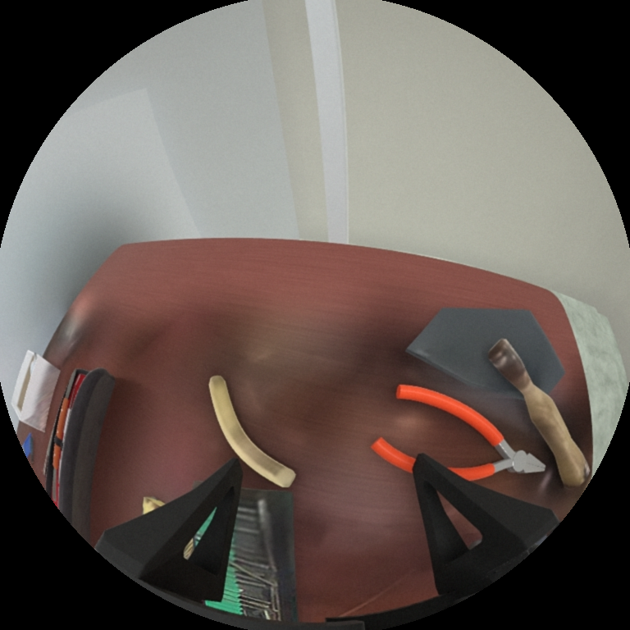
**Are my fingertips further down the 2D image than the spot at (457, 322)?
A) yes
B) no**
A

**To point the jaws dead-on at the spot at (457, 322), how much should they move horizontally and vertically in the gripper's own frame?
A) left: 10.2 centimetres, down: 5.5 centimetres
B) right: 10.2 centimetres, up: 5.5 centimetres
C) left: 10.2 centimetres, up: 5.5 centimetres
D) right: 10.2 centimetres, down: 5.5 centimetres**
B

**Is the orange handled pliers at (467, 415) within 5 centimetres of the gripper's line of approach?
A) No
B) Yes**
A

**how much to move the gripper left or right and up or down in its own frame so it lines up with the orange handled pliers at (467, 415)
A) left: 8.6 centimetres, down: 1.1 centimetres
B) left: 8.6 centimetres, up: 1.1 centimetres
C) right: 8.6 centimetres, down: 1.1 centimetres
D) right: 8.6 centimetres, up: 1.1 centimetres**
D

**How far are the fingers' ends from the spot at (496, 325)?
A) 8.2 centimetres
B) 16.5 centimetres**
B

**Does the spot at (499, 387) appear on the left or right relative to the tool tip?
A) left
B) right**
B

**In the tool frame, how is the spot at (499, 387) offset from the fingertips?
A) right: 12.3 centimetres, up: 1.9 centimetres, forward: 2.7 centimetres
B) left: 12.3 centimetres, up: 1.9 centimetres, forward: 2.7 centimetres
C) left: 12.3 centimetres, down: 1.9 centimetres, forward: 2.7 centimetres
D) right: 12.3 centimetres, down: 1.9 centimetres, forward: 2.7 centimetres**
A

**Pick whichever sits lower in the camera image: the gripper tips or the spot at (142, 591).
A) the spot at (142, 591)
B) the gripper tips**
A

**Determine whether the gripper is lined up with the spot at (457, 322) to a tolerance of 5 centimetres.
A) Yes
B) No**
B

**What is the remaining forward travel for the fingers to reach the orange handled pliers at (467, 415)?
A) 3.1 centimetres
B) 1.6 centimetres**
B

